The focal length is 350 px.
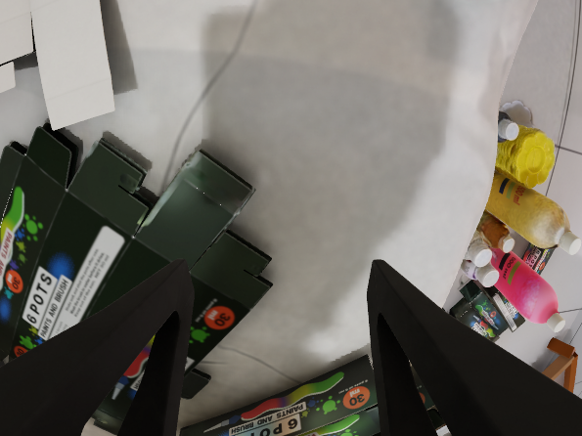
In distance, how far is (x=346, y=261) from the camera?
0.183m

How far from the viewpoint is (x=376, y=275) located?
0.087m

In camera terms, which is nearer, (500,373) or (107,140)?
(500,373)

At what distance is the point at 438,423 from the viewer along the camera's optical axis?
178 millimetres

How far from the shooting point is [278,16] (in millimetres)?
126

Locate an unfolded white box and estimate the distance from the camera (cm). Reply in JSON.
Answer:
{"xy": [77, 77], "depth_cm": 11.3}

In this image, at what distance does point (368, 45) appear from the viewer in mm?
136

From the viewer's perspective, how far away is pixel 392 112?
0.500ft

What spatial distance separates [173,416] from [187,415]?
0.185 metres

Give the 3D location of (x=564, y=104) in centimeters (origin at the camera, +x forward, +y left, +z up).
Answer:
(46.5, -48.8, 21.3)

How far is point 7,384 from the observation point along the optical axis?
1.35 inches

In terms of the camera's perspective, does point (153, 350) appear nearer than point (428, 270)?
Yes

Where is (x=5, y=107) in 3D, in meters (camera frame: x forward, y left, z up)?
(0.127, 0.143, 0.058)

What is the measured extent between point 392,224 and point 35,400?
0.555ft

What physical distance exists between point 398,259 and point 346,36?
11.9cm

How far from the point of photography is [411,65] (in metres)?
0.141

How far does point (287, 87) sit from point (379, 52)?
4.4 cm

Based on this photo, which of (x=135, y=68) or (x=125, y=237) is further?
(x=125, y=237)
